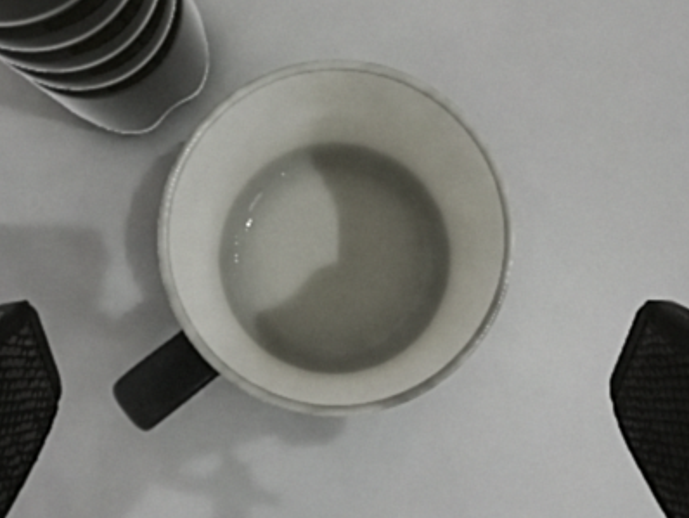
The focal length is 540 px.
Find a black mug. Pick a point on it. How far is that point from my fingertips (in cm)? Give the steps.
Where the fingertips would meet: pixel (333, 342), depth ≈ 9.5 cm
Black mug: pixel (357, 245), depth ≈ 20.9 cm
Forward = object depth − fingertip depth = 20.9 − 9.5 = 11.4 cm
Right of the fingertips ≈ 1.0 cm
Down from the fingertips ≈ -2.4 cm
Straight-line distance = √(forward² + right² + down²) = √(11.4² + 1.0² + (-2.4)²) = 11.7 cm
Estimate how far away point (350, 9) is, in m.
0.22
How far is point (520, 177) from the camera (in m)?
0.21
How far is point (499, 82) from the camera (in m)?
0.22
